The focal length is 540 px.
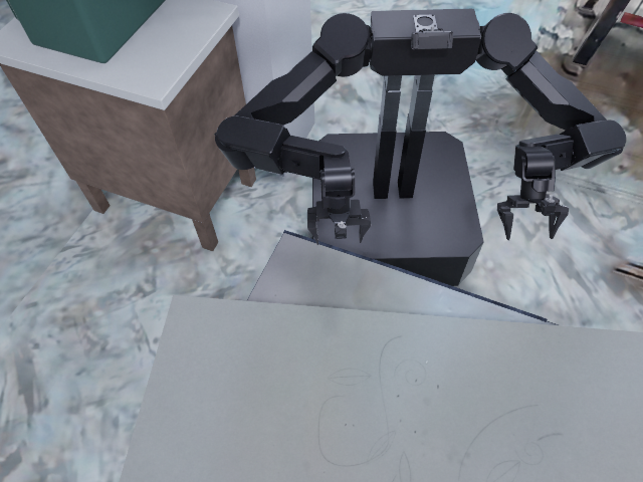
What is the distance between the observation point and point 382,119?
5.634 ft

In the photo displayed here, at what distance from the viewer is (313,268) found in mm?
1314

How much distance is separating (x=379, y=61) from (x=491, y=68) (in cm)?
30.5

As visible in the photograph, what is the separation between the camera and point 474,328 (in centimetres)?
120.8

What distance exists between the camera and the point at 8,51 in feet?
5.32

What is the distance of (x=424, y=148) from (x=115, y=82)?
1.18 meters

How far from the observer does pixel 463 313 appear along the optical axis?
1.24m

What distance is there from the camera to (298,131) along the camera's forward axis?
7.946ft

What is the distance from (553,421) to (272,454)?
1.857ft

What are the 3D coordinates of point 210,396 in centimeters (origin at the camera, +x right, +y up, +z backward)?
(-23.2, -32.5, -113.6)

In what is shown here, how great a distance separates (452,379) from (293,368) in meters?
0.34

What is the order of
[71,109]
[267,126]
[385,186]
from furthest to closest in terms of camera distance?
[385,186] → [71,109] → [267,126]

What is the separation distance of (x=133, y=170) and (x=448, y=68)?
3.706ft

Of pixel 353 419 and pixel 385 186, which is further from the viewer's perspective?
pixel 385 186

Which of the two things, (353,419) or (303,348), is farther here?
(303,348)

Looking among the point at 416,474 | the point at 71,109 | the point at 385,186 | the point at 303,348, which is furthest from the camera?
the point at 385,186

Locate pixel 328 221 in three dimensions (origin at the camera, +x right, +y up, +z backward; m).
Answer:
(0.024, 0.071, -1.979)

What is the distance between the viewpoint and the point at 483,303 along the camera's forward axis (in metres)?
1.25

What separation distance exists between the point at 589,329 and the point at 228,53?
136.4 cm

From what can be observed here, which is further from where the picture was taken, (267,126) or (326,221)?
(326,221)

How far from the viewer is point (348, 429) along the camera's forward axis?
1.09 meters

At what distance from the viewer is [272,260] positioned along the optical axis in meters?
1.33

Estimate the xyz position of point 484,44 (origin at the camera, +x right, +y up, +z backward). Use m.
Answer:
(0.400, 0.481, -1.331)
